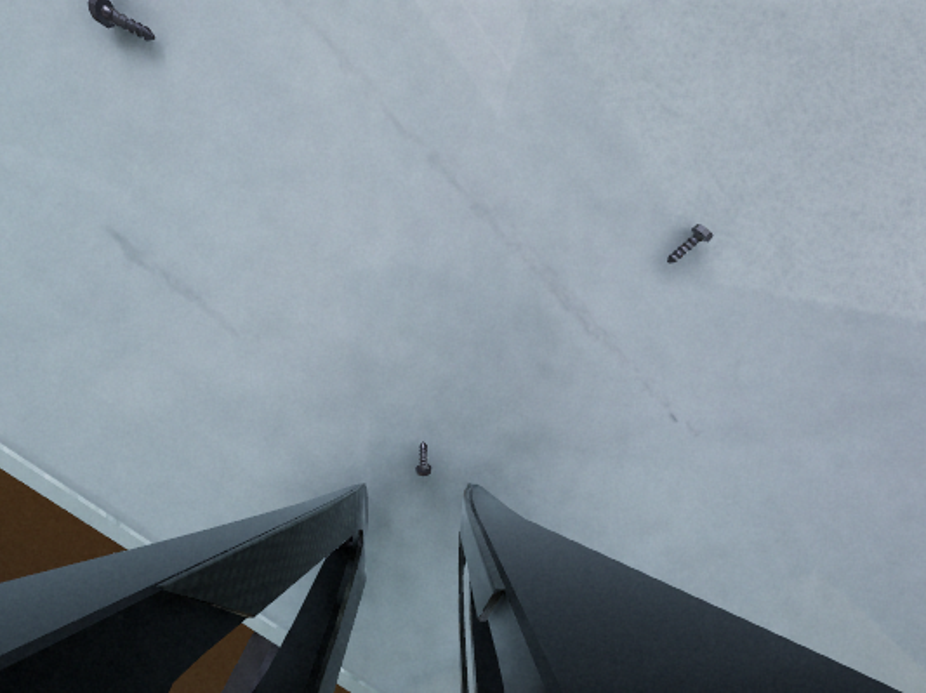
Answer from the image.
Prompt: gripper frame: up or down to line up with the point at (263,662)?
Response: down

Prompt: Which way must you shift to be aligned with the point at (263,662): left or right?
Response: left

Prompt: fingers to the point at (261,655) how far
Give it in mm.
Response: 235

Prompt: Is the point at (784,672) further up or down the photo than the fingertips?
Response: down

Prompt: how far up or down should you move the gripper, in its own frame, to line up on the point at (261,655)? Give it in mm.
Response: down: 173

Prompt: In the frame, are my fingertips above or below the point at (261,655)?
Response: above

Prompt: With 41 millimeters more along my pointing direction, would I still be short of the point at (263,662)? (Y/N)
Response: Y

